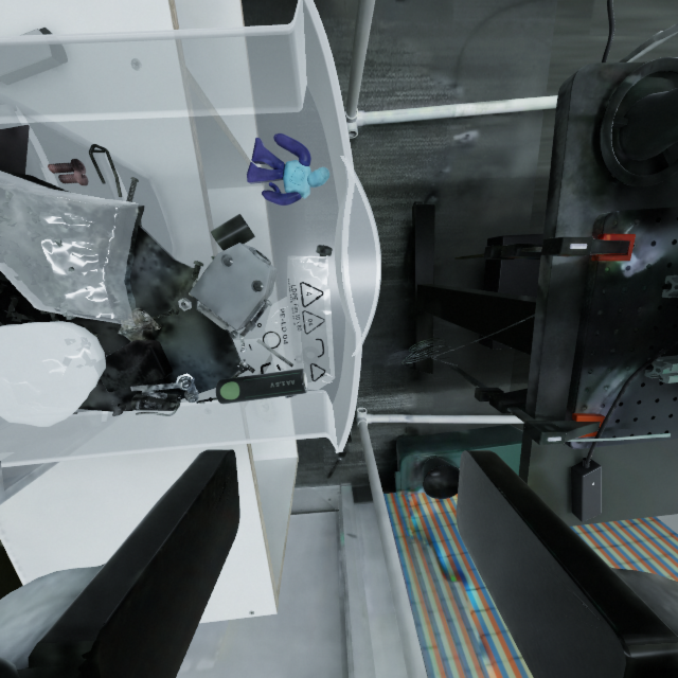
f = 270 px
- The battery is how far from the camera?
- 14.7 cm
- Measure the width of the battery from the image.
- 1.4 cm
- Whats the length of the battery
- 5.0 cm
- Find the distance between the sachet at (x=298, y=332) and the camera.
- 15.1 cm
